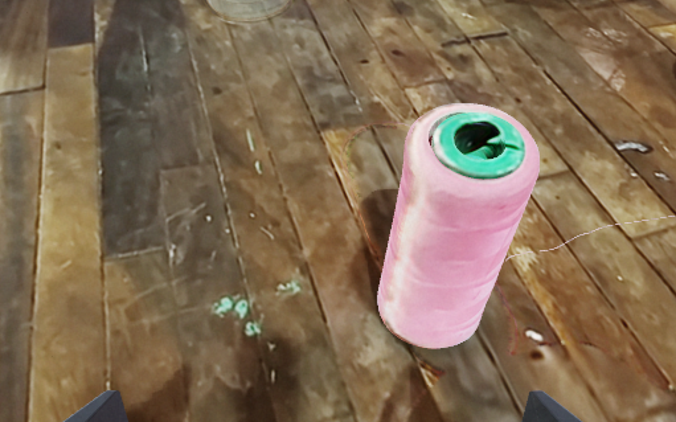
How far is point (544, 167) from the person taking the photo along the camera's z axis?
1.049ft

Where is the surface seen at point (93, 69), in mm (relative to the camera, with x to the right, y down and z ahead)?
(-187, -108, 392)

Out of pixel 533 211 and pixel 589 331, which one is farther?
pixel 533 211

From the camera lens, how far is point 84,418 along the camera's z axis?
105mm

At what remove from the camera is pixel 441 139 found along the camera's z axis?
169 mm

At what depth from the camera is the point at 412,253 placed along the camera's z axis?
19.3 centimetres

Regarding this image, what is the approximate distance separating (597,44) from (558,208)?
0.594ft

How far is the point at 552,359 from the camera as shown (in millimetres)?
239

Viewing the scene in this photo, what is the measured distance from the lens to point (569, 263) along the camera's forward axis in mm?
274

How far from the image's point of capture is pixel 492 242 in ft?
0.584

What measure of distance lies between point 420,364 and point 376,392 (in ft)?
0.083

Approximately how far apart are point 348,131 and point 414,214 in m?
0.173

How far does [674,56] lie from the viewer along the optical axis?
392mm

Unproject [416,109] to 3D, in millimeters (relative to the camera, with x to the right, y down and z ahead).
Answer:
(55, -70, 357)

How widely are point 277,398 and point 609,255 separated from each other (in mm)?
193

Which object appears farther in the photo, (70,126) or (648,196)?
(70,126)

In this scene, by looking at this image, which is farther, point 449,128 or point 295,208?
point 295,208
